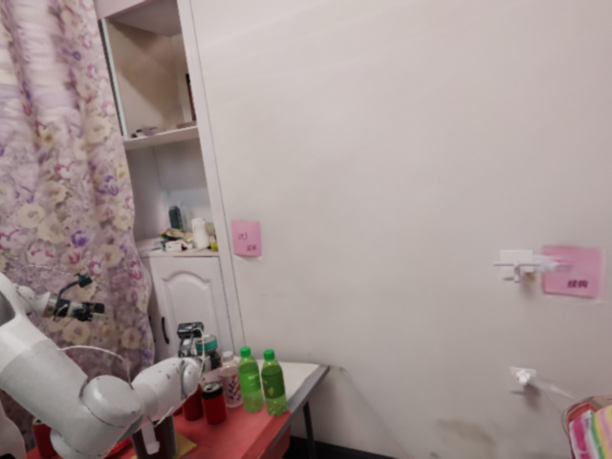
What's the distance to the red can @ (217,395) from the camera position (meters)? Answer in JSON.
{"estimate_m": 1.24}
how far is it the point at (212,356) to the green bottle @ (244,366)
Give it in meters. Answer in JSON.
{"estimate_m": 0.12}
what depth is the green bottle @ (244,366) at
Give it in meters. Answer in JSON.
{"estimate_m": 1.26}
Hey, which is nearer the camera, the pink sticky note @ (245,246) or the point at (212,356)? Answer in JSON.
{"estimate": "point at (212,356)"}
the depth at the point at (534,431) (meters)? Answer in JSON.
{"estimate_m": 1.27}
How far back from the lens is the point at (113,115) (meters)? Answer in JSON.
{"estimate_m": 1.81}
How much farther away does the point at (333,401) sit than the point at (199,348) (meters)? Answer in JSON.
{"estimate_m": 0.39}
